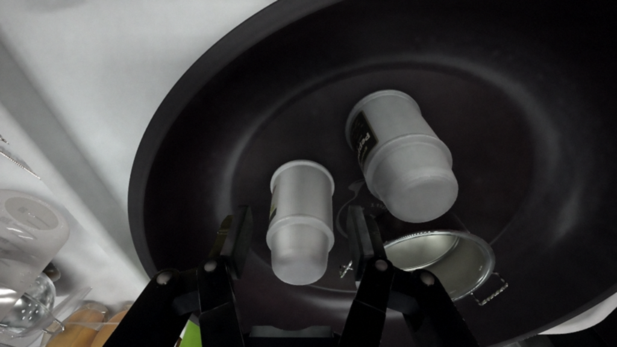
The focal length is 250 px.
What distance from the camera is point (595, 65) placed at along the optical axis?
11.5 centimetres

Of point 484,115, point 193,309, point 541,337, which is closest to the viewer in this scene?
point 193,309

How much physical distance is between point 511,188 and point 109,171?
11.67 inches

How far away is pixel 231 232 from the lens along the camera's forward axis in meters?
0.13

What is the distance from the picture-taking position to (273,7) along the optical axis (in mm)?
79

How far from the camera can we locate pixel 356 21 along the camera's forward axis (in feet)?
0.36

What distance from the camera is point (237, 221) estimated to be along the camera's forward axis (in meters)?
0.14

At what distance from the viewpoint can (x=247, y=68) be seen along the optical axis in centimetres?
11.1

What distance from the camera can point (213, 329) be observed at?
0.09 m

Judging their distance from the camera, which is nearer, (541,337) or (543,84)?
(543,84)

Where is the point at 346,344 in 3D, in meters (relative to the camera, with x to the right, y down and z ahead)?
(0.012, 0.056, 0.082)

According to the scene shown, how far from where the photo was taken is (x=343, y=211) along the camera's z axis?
7.81 inches

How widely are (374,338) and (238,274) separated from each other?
73mm

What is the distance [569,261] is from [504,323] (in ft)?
0.25

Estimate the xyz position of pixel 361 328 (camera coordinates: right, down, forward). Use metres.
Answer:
(0.018, 0.053, 0.086)

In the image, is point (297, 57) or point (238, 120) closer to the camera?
point (297, 57)

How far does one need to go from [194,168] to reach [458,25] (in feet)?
0.53

